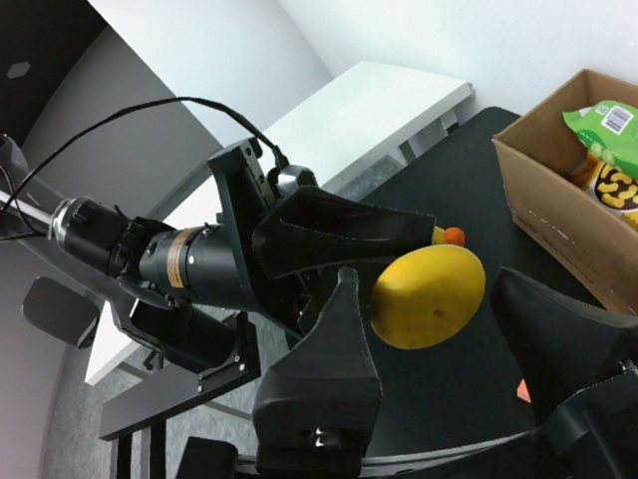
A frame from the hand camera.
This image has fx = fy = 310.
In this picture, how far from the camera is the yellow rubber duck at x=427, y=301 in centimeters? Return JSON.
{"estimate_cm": 10.6}
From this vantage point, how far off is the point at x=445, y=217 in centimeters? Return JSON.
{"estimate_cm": 46.3}
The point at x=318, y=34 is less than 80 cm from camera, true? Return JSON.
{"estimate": false}
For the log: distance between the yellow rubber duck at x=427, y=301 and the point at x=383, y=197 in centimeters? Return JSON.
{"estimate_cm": 49.0}
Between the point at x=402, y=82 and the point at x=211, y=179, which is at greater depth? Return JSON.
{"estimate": "point at x=211, y=179"}
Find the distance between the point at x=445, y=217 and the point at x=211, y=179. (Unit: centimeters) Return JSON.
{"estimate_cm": 90.8}
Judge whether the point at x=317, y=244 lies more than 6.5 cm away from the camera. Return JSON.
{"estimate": true}
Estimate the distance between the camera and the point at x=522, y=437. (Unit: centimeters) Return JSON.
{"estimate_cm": 3.4}
